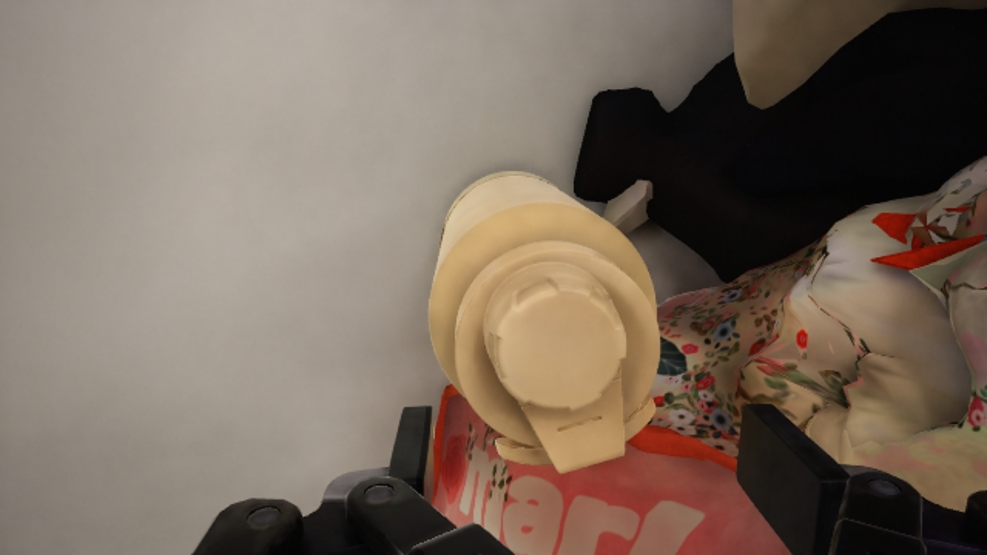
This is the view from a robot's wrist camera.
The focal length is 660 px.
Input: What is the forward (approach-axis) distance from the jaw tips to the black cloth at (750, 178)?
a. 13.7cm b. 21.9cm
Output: b
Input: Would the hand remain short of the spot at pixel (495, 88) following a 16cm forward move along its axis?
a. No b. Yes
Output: b
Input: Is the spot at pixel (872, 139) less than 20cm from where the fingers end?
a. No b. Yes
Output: a
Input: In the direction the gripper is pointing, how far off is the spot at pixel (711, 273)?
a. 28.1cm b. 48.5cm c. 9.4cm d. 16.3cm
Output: a
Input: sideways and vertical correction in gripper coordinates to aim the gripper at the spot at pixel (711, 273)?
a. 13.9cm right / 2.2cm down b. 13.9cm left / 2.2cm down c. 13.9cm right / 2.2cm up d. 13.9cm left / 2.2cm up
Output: a
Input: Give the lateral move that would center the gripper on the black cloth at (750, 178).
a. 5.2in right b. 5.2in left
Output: a
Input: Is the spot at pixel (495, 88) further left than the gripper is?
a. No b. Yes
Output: b
